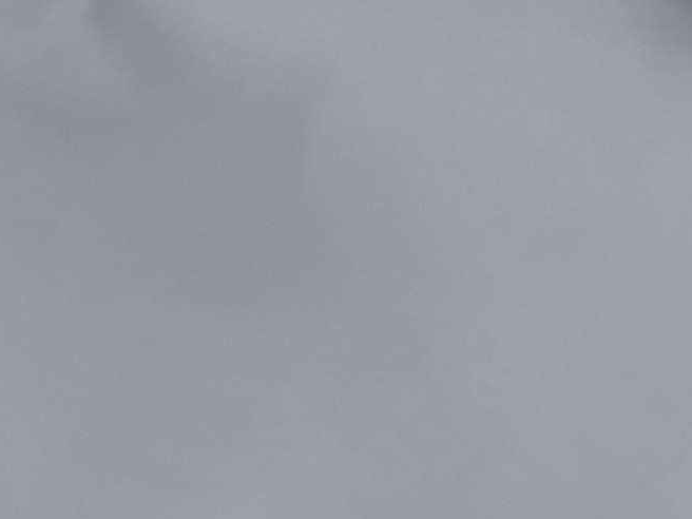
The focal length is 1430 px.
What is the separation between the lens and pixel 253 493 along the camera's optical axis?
0.327 metres

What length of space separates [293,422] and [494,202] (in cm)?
10.2

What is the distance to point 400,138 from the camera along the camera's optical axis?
1.368ft

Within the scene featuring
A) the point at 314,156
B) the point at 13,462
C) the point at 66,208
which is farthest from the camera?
the point at 314,156

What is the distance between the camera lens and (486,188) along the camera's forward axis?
412 millimetres

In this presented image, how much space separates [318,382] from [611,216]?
4.49 inches

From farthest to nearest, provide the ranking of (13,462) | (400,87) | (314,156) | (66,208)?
(400,87), (314,156), (66,208), (13,462)

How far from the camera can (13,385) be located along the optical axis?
329 mm

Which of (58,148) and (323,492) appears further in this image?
(58,148)

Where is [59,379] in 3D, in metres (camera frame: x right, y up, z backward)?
(-0.067, -0.028, -0.334)

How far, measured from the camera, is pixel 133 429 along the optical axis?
12.98 inches

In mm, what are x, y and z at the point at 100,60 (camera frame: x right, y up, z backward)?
(-70, 57, -408)

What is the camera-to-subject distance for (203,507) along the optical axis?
32.1 centimetres

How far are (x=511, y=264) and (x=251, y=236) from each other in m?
0.072

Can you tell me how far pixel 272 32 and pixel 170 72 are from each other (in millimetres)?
40

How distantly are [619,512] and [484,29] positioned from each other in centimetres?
17.7

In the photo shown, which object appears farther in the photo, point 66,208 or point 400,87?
point 400,87

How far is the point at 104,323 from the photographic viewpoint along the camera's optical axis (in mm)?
347

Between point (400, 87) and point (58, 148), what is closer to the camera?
point (58, 148)

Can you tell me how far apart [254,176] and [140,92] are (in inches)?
1.68

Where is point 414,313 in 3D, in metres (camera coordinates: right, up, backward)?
(0.018, -0.014, -0.374)

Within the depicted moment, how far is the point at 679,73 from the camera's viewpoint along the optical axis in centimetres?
47.1

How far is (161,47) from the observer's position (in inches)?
16.46
